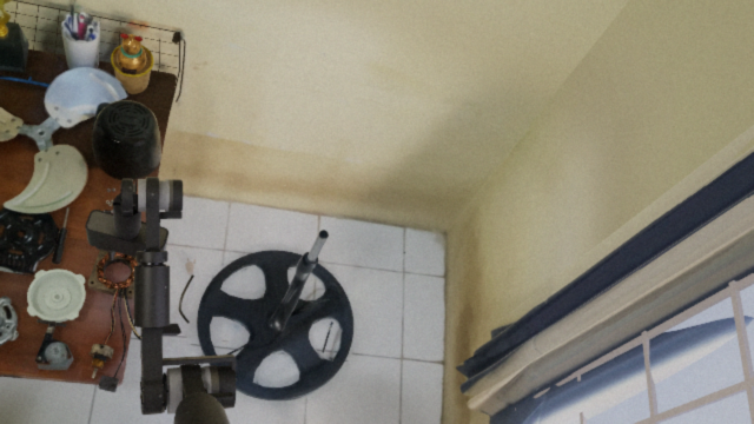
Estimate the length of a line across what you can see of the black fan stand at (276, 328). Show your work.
Real size ≈ 48.2 cm
Edges: (252, 253), (299, 397)
Apparent size = √((299 - 252)² + (397 - 253)²) = 151 px
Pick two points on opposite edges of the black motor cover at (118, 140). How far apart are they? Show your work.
Real size ≈ 14.1 cm
Edges: (91, 140), (159, 140)
Apparent size = 159 - 91 = 68 px
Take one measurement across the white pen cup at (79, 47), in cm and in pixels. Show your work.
Real size ≈ 7.1 cm
Edges: (65, 47), (98, 47)
Apparent size = 98 - 65 = 33 px
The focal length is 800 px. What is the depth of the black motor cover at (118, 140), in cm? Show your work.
Distance from the camera = focal length · real size / apparent size = 800 · 14.1 / 68 = 165.9 cm
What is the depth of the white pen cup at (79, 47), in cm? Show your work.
Distance from the camera = focal length · real size / apparent size = 800 · 7.1 / 33 = 172.1 cm
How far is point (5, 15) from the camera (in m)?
1.727
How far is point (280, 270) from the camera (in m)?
2.540
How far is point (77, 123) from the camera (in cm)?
178.9
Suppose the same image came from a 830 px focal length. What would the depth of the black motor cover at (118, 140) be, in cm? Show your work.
Distance from the camera = focal length · real size / apparent size = 830 · 14.1 / 68 = 172.1 cm
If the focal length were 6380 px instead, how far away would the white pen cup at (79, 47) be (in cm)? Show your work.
Distance from the camera = focal length · real size / apparent size = 6380 · 7.1 / 33 = 1372.7 cm
